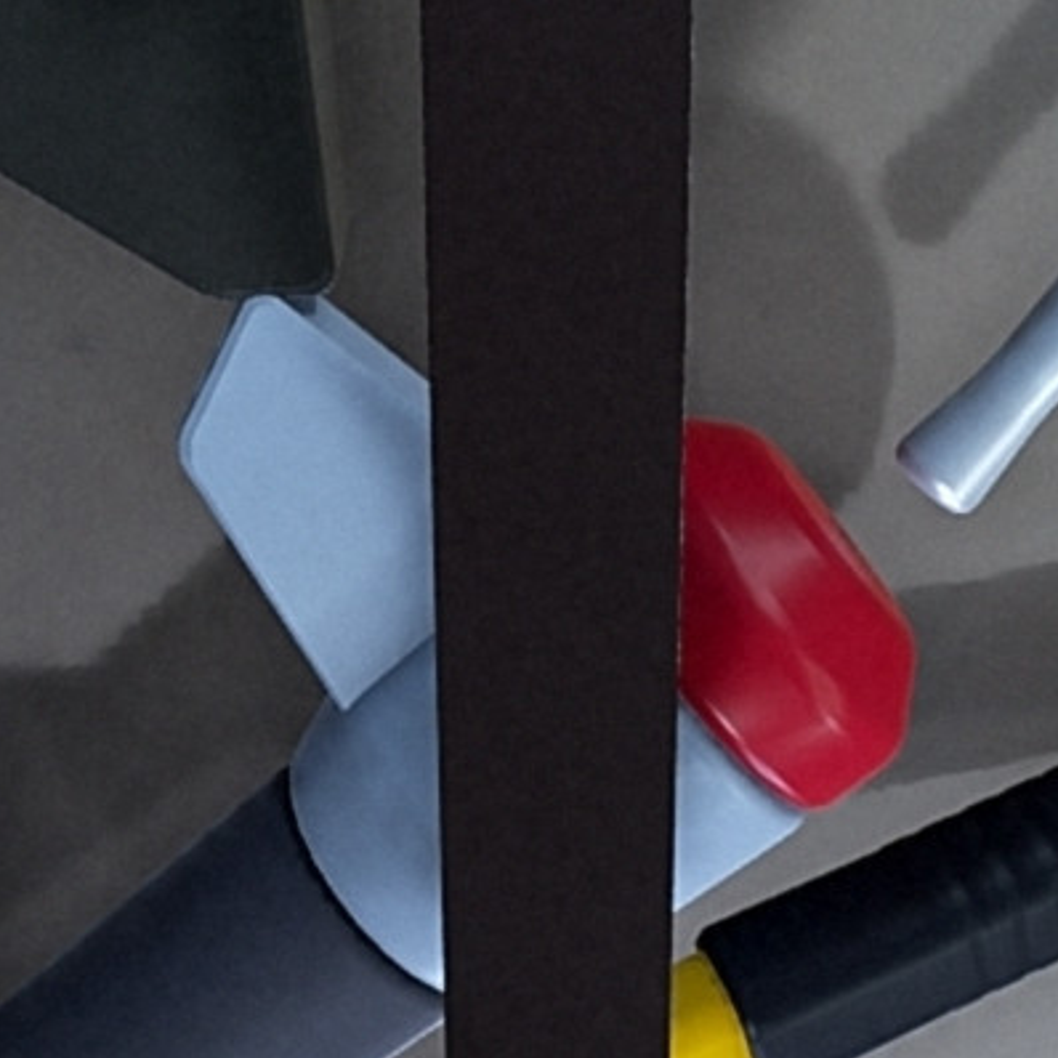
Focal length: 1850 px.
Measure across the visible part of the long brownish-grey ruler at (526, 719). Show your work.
Real size ~ 2.2 cm
Opposite edges: (435, 719), (677, 719)
Size in the image = 677 - 435 = 242 px
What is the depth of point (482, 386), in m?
0.157
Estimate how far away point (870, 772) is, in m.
0.245
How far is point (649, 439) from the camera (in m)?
0.156
